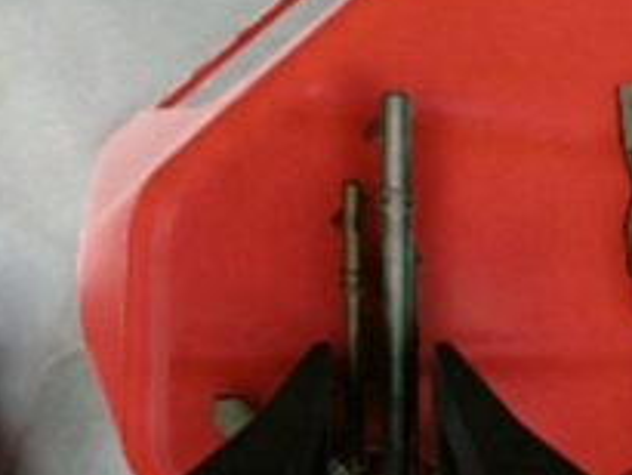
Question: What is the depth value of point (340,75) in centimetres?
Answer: 10.9 cm

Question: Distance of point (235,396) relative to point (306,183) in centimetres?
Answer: 4.1 cm

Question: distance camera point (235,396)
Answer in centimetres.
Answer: 11.5 cm

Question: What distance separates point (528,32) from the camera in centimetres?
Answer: 11.3 cm

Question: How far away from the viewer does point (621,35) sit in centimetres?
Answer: 11.7 cm

